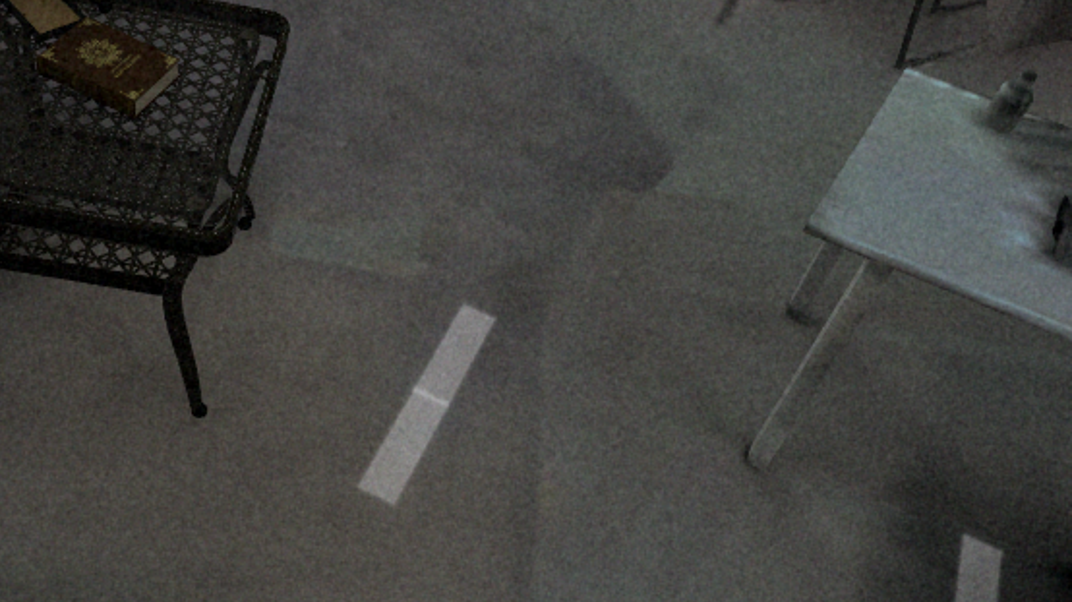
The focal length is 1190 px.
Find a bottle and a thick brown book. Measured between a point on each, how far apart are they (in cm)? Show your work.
Bottle: pixel (1014, 90), depth ≈ 240.0 cm
Thick brown book: pixel (97, 70), depth ≈ 224.6 cm
Offset across the image ≈ 180.1 cm
Depth offset = 240.0 − 224.6 = 15.4 cm
Total distance = √(offset across the image² + depth offset²) = √(180.1² + 15.4²) = 180.8 cm
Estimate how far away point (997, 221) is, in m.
2.272
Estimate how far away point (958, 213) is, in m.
2.269
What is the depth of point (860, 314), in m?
2.307
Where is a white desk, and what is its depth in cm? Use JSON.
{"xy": [947, 217], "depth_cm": 225.5}
